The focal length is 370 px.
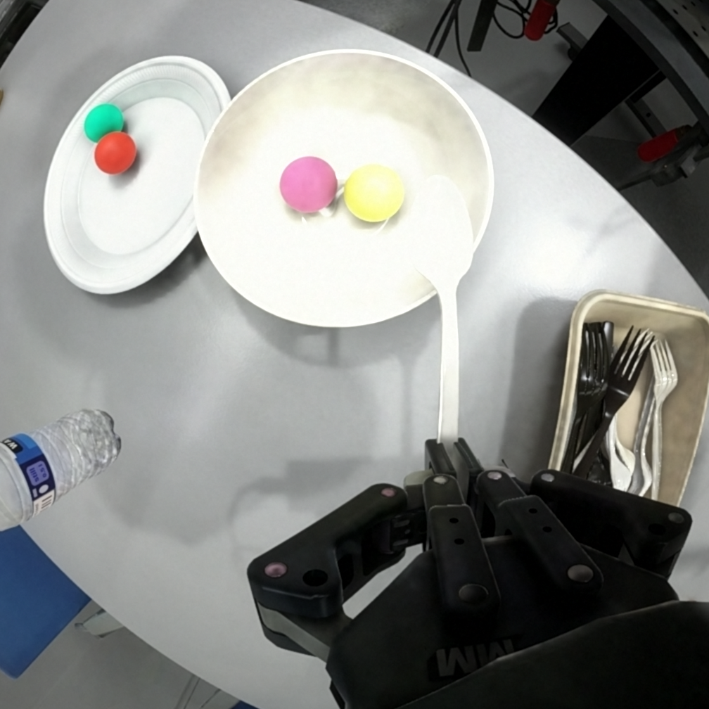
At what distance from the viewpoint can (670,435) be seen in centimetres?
23.4

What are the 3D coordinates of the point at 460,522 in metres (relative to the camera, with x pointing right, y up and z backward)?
(0.027, -0.043, -0.087)

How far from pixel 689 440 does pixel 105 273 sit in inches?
20.33

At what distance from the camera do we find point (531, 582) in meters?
0.068

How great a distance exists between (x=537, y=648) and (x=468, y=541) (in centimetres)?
4.7

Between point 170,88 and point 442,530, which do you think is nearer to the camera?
point 442,530

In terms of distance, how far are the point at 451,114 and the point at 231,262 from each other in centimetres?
16.4

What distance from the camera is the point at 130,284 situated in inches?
10.08

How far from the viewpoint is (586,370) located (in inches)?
9.10

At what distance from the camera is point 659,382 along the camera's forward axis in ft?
0.762

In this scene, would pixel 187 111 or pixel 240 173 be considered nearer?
pixel 240 173

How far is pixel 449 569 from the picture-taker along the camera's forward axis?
2.73 inches

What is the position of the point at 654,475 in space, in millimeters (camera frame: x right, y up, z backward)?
(265, -107, -240)

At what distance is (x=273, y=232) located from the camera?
0.821 feet

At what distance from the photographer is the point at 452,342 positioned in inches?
5.93

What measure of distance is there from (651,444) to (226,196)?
1.316 ft

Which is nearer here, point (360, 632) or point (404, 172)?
point (360, 632)
